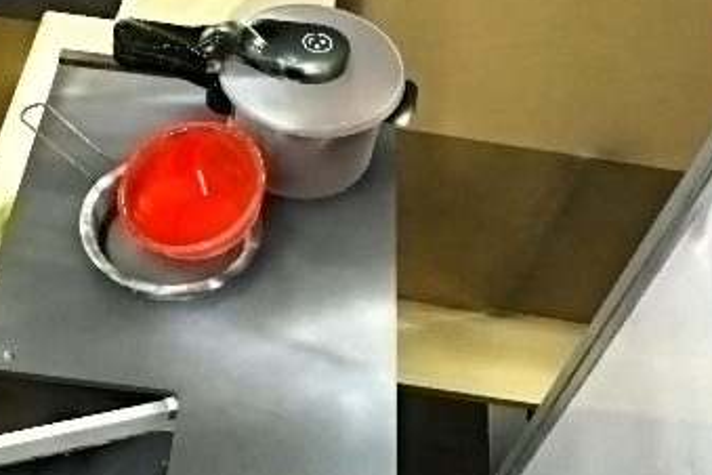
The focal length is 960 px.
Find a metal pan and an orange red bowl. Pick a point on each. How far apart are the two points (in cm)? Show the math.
Metal pan: pixel (120, 257), depth ≈ 69.4 cm
Orange red bowl: pixel (200, 177), depth ≈ 71.6 cm
Difference in the image plane ≈ 8.3 cm
Depth difference = 71.6 − 69.4 = 2.2 cm
Distance = √(difference in the image plane² + depth difference²) = √(8.3² + 2.2²) = 8.6 cm
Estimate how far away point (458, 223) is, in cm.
121.9
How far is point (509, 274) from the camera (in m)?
1.283
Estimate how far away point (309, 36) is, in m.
0.688
